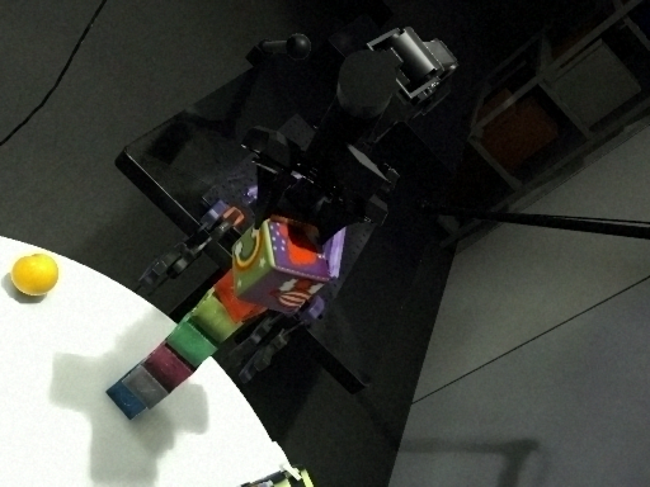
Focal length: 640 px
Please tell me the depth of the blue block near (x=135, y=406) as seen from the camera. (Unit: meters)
0.893
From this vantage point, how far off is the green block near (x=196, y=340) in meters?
0.803
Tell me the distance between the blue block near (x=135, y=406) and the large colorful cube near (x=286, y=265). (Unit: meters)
0.374
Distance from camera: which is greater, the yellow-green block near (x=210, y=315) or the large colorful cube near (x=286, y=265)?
yellow-green block
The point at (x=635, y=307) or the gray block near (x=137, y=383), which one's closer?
gray block near (x=137, y=383)
